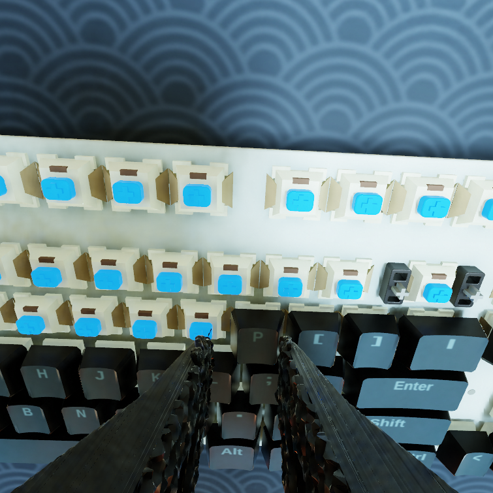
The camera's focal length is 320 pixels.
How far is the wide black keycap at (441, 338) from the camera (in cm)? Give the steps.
Real size: about 1.7 cm
Endpoints: (440, 369), (442, 316)
Size in the image = sqrt((442 - 440)^2 + (369 - 316)^2) = 53 px
Distance from the camera = focal length * real size / size in the image = 320 * 1.7 / 53 = 10.3 cm
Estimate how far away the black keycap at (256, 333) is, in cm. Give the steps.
Real size: about 1.7 cm
Endpoints: (255, 362), (258, 309)
Size in the image = sqrt((258 - 255)^2 + (362 - 309)^2) = 53 px
Distance from the camera = focal length * real size / size in the image = 320 * 1.7 / 53 = 10.3 cm
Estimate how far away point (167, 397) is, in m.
0.061
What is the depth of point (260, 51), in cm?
11.7
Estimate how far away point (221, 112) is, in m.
0.122
